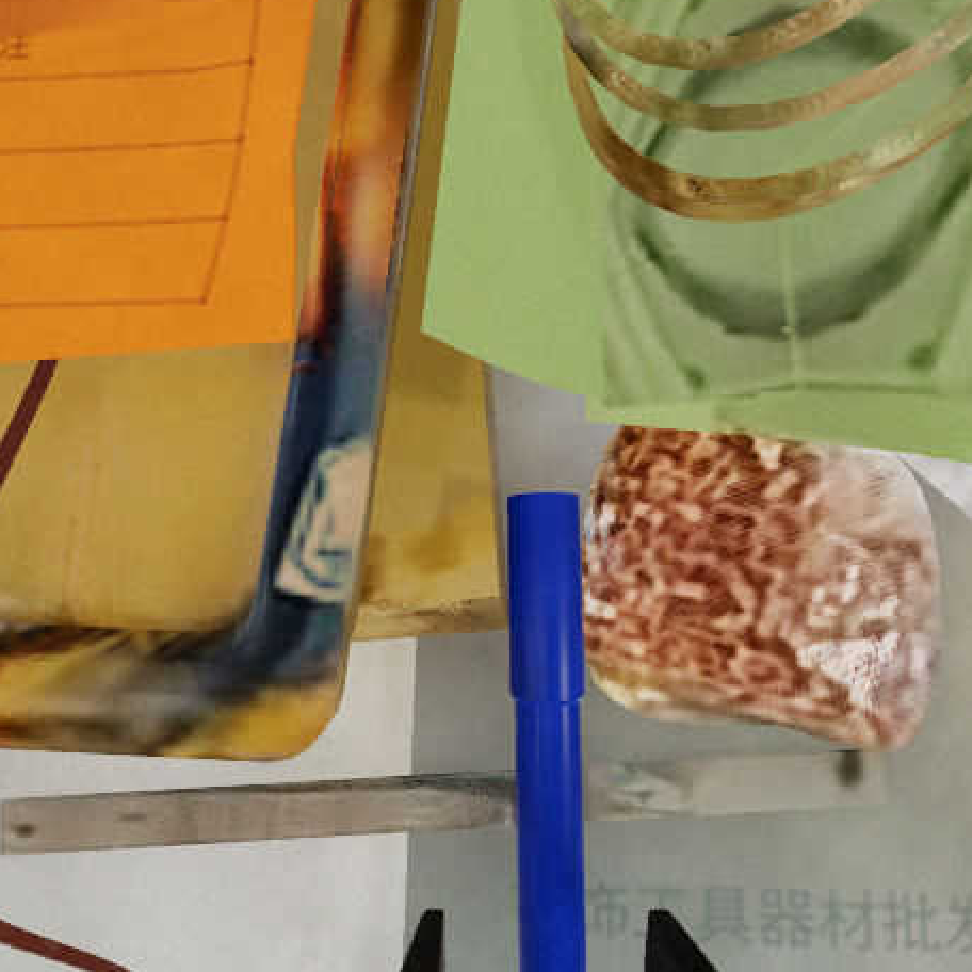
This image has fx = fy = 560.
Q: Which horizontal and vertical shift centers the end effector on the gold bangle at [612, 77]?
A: 0.8 cm to the right, then 13.4 cm up
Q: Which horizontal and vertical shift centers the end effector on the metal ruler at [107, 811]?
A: 8.1 cm to the left, then 1.0 cm up
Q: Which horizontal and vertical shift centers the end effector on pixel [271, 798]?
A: 5.0 cm to the left, then 1.2 cm up
